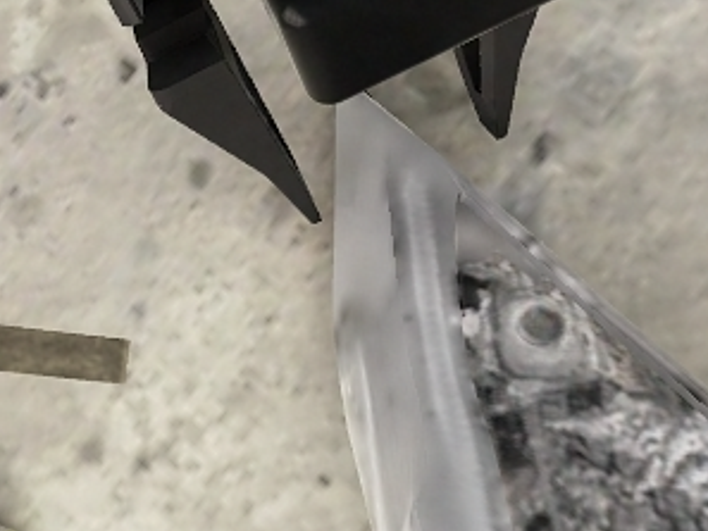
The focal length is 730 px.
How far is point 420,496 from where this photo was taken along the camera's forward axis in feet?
0.539

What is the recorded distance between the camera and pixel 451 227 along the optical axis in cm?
20.0

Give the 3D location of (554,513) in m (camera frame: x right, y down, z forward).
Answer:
(0.040, 0.051, 0.162)

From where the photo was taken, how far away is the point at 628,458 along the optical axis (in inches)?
6.63

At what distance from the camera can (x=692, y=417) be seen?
173mm

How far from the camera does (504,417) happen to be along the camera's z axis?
0.571ft

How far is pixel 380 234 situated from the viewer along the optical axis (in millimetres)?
209

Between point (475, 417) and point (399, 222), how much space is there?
0.058 m

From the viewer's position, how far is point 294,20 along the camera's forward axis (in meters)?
0.090

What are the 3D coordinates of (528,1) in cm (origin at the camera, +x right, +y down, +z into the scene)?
(2.3, -3.6, 10.4)

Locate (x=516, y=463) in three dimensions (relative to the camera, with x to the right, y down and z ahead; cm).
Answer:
(3.4, 4.3, 16.7)

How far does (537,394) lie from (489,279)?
0.108ft

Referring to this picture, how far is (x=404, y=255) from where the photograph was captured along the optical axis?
19.8 centimetres

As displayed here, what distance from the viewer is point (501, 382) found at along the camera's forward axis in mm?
179

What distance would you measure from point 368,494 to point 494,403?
0.051 m
